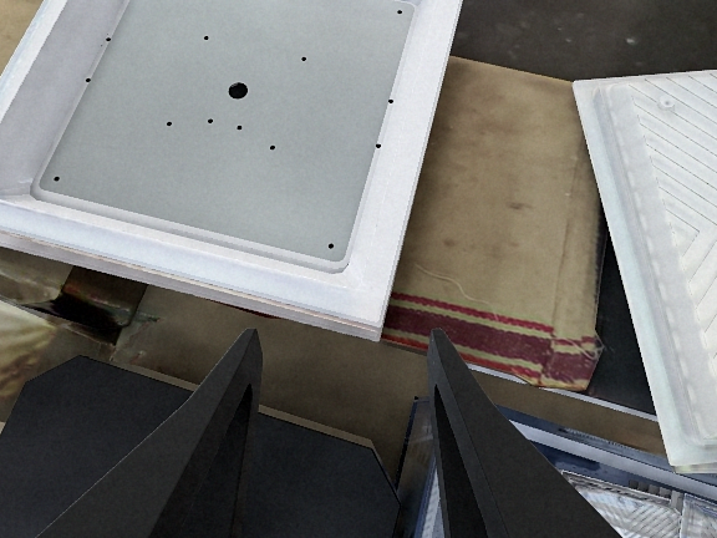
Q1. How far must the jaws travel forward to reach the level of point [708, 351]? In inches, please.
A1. 1.5 in

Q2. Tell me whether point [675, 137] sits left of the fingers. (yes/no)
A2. no

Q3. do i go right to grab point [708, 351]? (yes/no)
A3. yes

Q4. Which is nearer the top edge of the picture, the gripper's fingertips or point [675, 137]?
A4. point [675, 137]

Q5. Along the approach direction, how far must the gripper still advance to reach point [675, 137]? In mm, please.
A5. 130 mm

